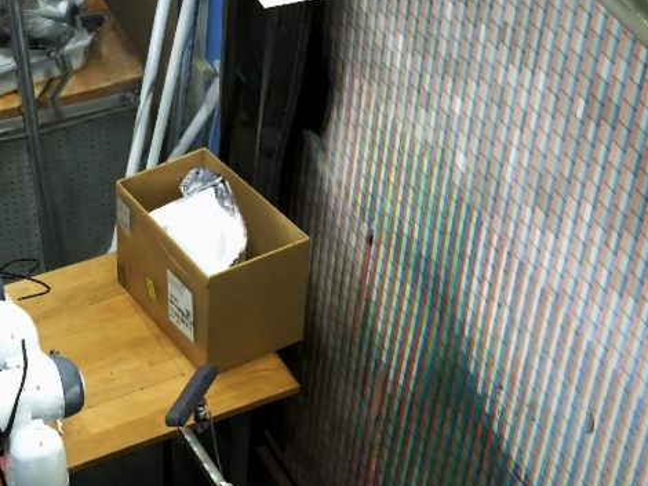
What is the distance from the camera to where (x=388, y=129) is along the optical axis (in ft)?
11.290

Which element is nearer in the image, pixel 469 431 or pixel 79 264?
pixel 469 431

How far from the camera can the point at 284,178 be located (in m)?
4.033

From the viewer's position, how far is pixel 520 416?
3.224 metres

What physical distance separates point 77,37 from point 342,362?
4.021 feet

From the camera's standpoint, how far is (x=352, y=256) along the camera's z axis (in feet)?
12.351

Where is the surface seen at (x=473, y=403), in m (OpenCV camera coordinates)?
(0.323, 0.347, 3.407)

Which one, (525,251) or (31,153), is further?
(31,153)

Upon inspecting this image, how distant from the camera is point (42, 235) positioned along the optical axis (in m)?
4.347

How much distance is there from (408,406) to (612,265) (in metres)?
1.021

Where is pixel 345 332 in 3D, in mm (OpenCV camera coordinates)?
(53, 221, 3910)

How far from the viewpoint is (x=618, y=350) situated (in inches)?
111.56

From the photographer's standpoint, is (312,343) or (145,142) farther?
(145,142)

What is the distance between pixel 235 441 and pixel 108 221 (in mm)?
1110

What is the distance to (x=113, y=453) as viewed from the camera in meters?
3.426

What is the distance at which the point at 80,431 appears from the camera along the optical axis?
11.351 ft

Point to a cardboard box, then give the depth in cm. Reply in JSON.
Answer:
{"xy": [247, 323], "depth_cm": 357.2}

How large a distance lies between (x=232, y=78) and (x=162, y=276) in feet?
1.891
